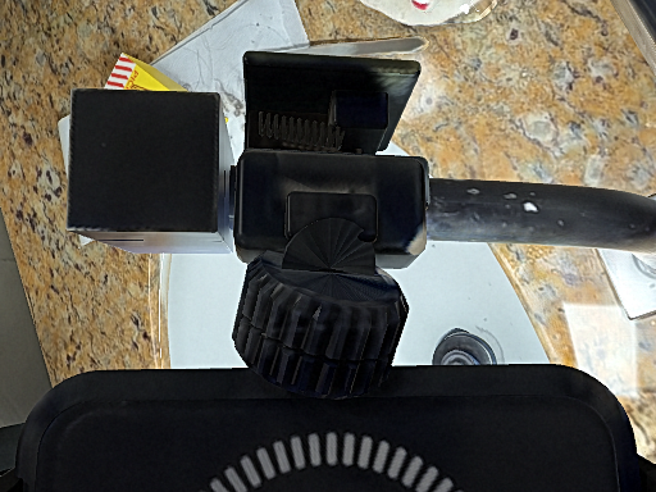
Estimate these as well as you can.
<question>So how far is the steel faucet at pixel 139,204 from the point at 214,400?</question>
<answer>0.039 m</answer>
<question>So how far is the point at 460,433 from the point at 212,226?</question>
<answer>0.054 m</answer>
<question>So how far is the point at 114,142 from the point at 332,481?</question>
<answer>0.067 m</answer>
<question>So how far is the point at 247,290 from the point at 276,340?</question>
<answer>0.008 m</answer>
